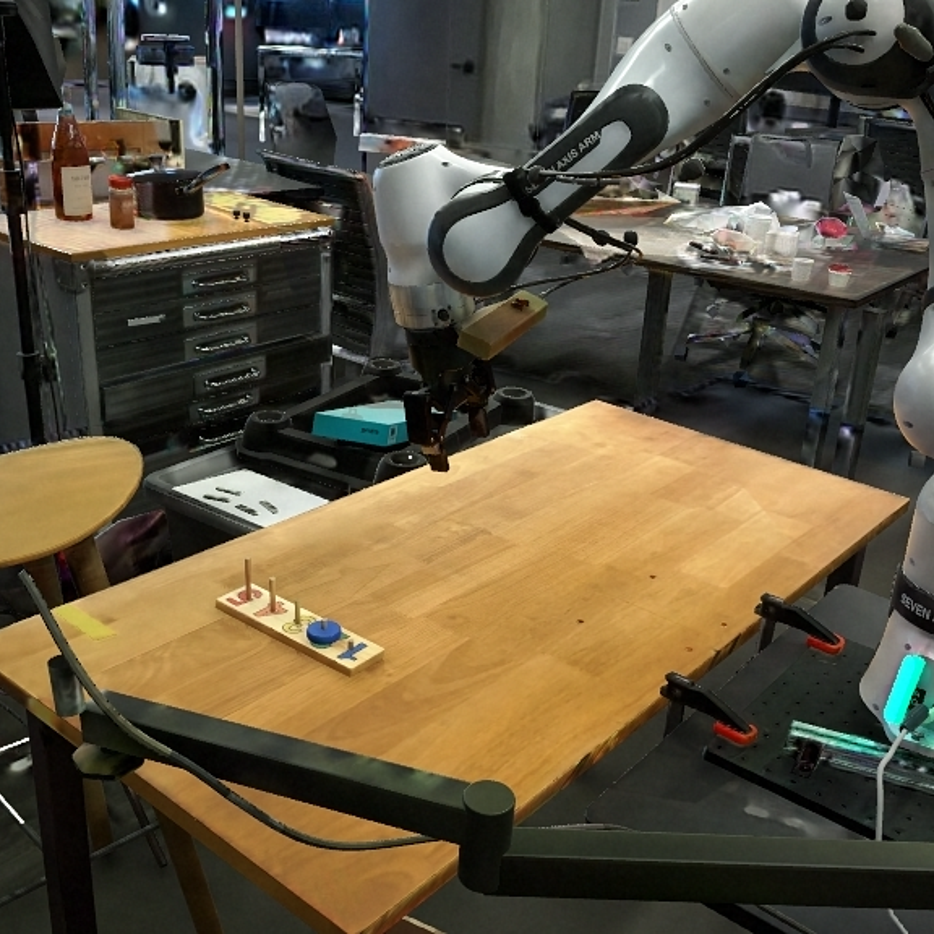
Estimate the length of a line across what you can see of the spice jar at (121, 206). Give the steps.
Actual span ≈ 11.5 cm
Endpoints: (121, 175), (121, 229)
Span in the image = 229 - 175 = 54 px
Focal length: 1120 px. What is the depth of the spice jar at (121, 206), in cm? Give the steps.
Depth = focal length * actual span / span in the image = 1120 * 11.5 / 54 = 238.5 cm
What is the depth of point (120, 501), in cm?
144.2
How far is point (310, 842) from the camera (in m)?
0.560
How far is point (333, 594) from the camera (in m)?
1.348
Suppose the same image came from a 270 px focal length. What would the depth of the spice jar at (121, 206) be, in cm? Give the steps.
Depth = focal length * actual span / span in the image = 270 * 11.5 / 54 = 57.5 cm
